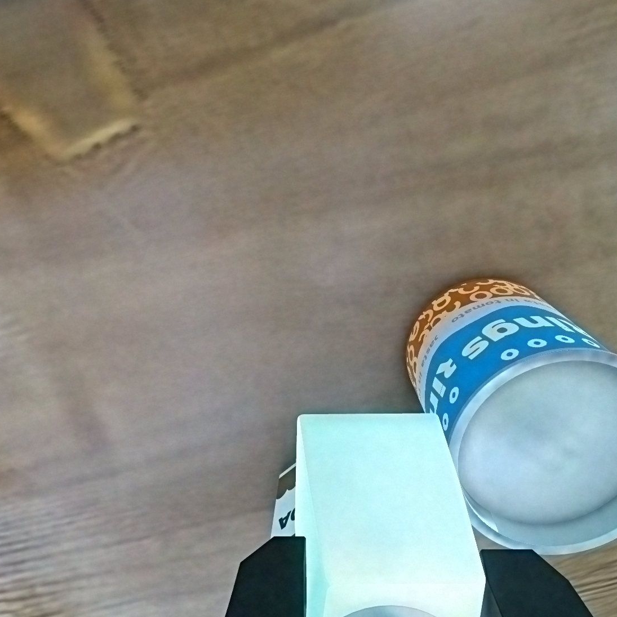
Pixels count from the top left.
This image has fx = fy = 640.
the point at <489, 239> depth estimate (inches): 10
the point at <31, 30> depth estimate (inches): 9
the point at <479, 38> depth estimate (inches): 9
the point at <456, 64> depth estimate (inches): 9
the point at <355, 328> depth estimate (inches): 10
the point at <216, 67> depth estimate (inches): 9
